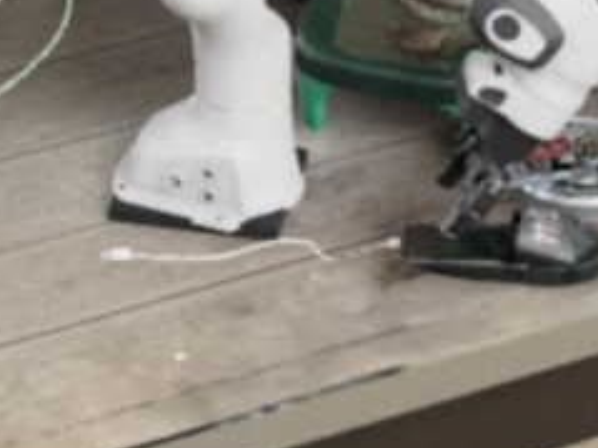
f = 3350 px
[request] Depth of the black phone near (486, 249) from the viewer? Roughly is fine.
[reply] 3.8 m
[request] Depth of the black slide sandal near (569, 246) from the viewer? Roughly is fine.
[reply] 3.8 m
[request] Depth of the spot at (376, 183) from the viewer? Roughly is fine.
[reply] 4.0 m
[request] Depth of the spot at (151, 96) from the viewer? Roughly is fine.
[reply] 4.2 m
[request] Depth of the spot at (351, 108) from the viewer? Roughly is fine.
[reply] 4.1 m
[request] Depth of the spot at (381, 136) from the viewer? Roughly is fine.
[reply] 4.1 m
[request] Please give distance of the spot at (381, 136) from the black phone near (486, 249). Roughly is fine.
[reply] 0.3 m
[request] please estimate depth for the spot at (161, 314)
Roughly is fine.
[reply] 3.8 m
